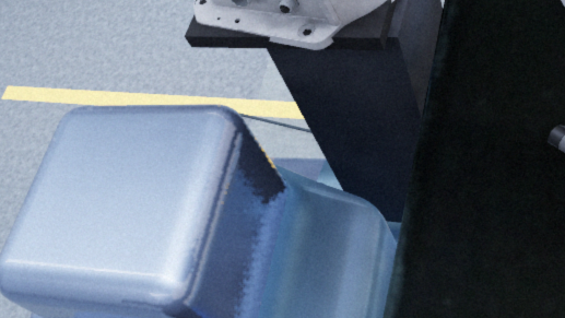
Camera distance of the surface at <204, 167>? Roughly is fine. ~60cm.
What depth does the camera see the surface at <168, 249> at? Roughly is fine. ~56cm.
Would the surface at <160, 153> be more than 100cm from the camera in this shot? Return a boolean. False
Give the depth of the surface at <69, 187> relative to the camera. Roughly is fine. ~63cm.
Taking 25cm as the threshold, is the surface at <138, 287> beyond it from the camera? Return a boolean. True
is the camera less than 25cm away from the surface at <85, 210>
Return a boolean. False
